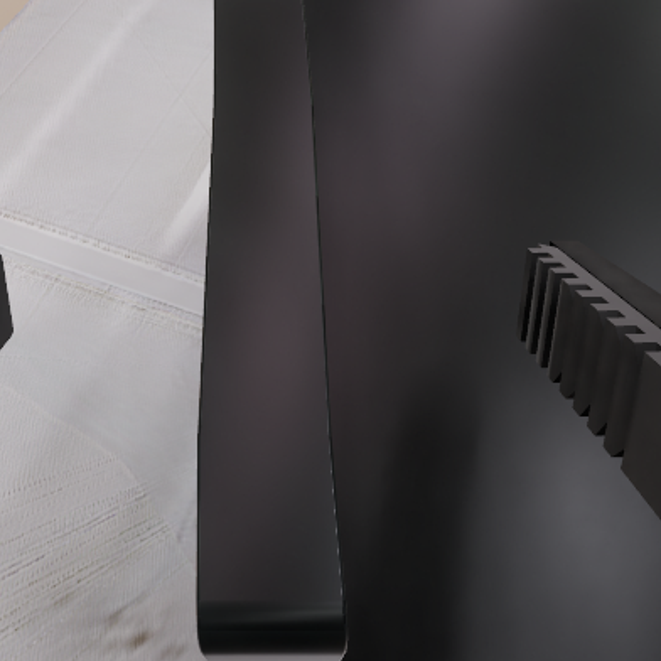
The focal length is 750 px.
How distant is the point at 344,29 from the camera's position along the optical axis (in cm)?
16.3

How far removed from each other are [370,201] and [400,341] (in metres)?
0.030

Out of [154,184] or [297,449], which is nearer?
[297,449]

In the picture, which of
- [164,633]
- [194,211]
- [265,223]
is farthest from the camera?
[194,211]

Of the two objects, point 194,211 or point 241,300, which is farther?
point 194,211

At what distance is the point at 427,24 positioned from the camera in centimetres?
16.5

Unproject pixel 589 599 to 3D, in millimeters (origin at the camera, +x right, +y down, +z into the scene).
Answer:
(35, 37, 104)

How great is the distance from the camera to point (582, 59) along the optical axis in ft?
0.528

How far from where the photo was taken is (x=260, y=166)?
0.097 m

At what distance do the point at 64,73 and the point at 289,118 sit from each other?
312 millimetres

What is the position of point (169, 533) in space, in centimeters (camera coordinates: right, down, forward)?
(-5.5, 7.0, 25.2)

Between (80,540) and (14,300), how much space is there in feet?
0.347

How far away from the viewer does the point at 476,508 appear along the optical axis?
0.109 metres

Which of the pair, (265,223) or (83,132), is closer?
(265,223)

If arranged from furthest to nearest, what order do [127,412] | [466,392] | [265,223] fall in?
[127,412], [466,392], [265,223]

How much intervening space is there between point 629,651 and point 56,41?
0.384m

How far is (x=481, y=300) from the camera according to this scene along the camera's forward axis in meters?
0.127

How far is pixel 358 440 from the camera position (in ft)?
0.371

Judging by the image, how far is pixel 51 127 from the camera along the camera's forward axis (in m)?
0.348

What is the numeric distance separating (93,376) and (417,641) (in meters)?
0.210

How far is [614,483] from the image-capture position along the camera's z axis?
0.112 m

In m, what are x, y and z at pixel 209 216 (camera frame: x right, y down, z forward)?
(-0.015, -0.014, 0.092)

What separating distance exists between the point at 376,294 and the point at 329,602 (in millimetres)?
66
